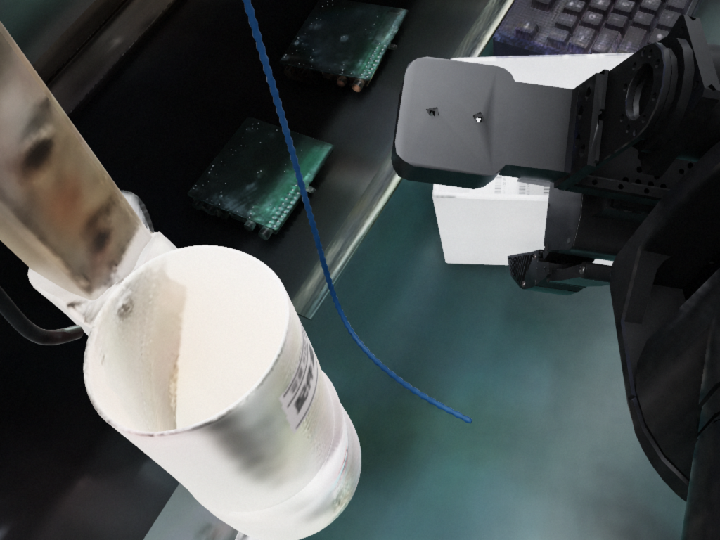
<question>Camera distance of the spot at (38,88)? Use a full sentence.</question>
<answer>Looking through the camera, the spot at (38,88) is about 229 mm away.</answer>
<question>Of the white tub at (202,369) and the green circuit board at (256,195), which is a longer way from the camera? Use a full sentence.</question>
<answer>Comparing the white tub at (202,369) with the green circuit board at (256,195), the object at greater depth is the green circuit board.</answer>
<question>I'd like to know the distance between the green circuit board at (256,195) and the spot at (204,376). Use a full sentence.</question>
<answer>The distance of the green circuit board at (256,195) from the spot at (204,376) is about 271 mm.</answer>
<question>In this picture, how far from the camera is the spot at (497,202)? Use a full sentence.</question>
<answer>The camera depth at the spot at (497,202) is 474 mm.</answer>
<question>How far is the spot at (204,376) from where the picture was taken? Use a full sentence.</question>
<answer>The spot at (204,376) lies at roughly 352 mm from the camera.</answer>
